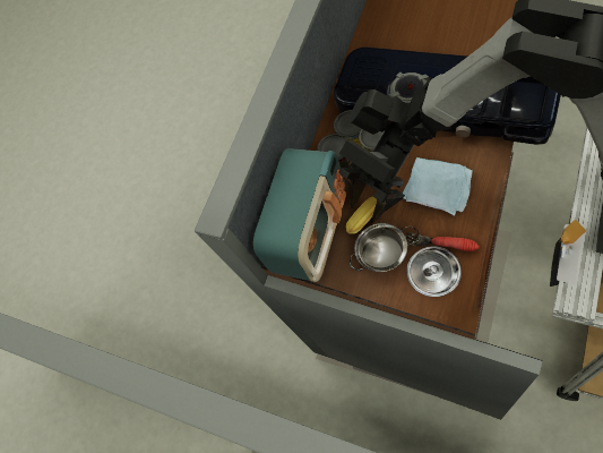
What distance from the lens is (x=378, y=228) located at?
1.008 m

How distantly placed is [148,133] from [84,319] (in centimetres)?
81.3

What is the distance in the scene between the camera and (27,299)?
204.9 cm

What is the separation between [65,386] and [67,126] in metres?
1.168

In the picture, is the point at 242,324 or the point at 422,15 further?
the point at 242,324

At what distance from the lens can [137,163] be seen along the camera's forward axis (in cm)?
220.7

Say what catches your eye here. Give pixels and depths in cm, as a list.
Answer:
- red handled fork (447, 242): 97.9 cm
- teal toy microwave (317, 173): 94.6 cm
- silver pot lid (441, 267): 97.7 cm
- silver metal pot (376, 253): 101.9 cm
- light blue cloth (447, 180): 104.0 cm

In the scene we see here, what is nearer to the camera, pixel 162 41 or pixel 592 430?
pixel 592 430

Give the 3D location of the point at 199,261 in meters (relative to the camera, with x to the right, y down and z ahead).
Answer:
(-0.369, 0.125, 1.942)

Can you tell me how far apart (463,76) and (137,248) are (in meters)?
1.565

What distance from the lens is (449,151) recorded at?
107.7 cm

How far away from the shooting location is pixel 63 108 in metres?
2.454

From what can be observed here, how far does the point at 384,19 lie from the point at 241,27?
4.234ft

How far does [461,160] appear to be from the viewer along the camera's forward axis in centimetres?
106.2

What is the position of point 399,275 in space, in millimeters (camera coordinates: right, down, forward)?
(180, 90, 992)

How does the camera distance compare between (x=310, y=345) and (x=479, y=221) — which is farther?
(x=310, y=345)

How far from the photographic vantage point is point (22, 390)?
1.890 m

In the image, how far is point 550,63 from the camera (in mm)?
639
